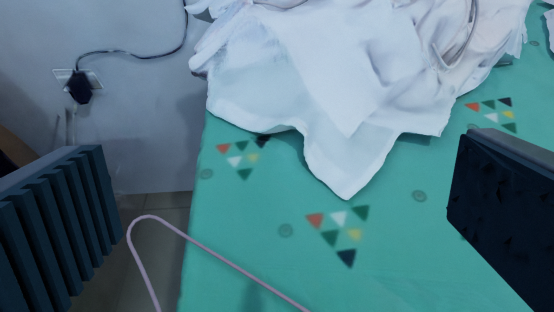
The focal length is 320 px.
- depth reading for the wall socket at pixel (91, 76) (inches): 35.2
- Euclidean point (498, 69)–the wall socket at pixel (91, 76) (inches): 37.6
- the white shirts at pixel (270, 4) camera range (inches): 15.7
